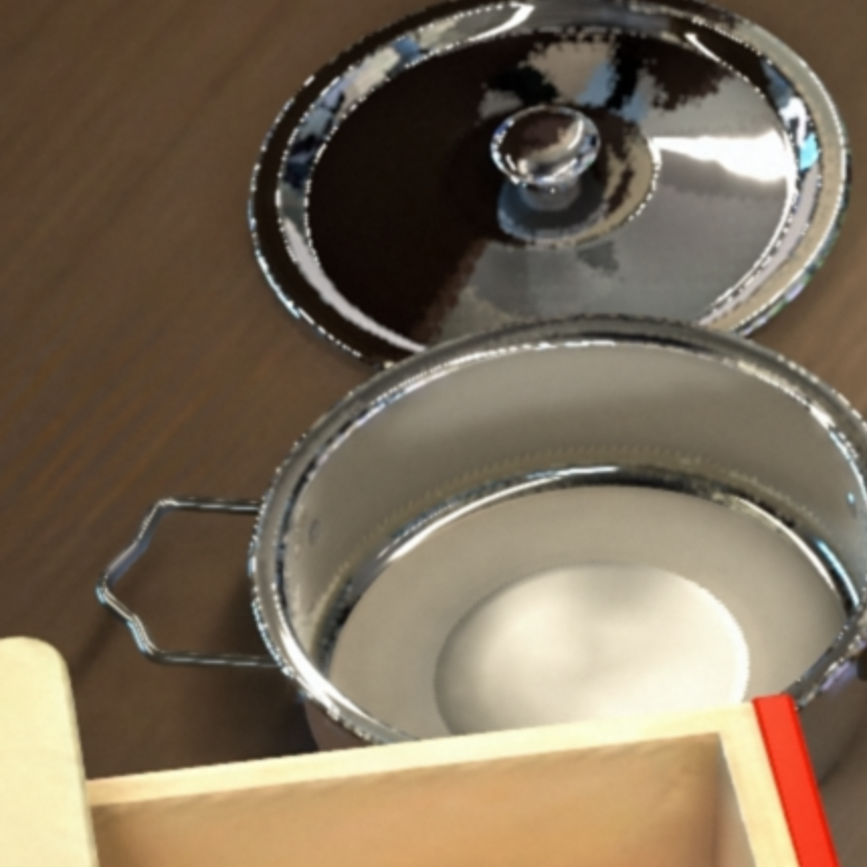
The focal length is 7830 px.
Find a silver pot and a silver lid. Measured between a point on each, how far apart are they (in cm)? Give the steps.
Silver pot: at (591, 572), depth ≈ 121.5 cm
Silver lid: at (453, 116), depth ≈ 128.9 cm
Difference across the image ≈ 7.7 cm
Depth difference = 128.9 - 121.5 = 7.4 cm
Distance = √(difference across the image² + depth difference²) = √(7.7² + 7.4²) = 10.7 cm
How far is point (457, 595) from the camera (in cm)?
121.4
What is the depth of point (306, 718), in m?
1.199
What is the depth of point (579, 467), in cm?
122.9
